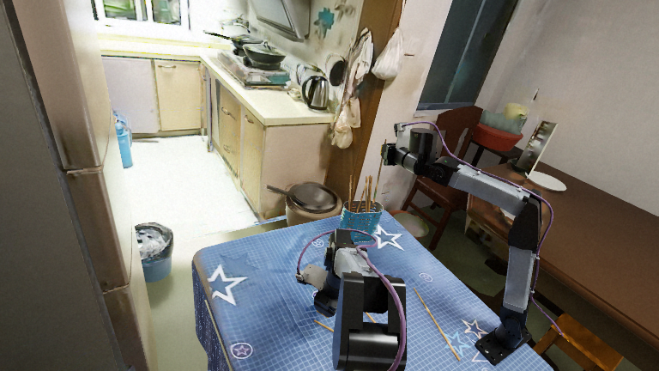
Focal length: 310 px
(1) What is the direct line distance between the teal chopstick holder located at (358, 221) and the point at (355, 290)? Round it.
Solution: 70cm.
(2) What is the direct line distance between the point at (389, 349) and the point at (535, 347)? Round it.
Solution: 152cm.
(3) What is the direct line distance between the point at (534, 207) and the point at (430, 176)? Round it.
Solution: 25cm.
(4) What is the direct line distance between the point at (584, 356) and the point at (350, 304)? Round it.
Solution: 151cm.
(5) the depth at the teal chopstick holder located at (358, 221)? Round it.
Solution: 113cm.
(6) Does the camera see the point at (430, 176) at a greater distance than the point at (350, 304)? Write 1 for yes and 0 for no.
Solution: 1
